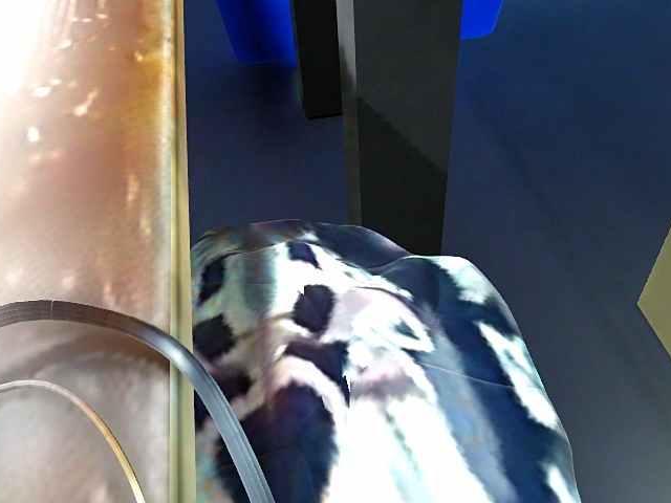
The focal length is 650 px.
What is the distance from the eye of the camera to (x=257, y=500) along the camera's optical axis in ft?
0.84

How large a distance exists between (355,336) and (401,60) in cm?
42.9

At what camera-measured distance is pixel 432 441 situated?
438 mm

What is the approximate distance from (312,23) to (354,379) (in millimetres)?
1303

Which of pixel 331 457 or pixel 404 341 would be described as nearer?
pixel 331 457

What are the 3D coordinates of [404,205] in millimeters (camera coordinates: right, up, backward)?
(103, 68, -970)

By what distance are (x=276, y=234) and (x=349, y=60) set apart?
260 mm

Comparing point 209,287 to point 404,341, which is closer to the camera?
point 404,341

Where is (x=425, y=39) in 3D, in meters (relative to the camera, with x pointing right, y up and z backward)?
(0.108, 0.256, -0.780)

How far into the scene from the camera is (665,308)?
3.910 feet

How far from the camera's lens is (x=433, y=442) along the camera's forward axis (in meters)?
0.44

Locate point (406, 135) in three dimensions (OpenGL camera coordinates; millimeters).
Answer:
(96, 157, -877)

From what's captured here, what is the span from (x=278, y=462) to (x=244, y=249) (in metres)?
0.28

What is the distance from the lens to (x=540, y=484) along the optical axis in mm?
441

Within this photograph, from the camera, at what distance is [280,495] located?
1.348 feet

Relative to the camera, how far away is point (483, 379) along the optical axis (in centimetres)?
49.8

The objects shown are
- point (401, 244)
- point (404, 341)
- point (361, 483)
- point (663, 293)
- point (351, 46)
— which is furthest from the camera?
point (663, 293)

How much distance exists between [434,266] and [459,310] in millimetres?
88

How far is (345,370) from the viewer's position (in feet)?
1.58

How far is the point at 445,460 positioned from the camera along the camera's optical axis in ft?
1.41

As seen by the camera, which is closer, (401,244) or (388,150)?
(388,150)

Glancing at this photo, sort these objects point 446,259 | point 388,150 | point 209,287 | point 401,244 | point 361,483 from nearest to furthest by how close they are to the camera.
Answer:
point 361,483 → point 209,287 → point 446,259 → point 388,150 → point 401,244

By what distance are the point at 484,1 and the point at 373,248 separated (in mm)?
1481
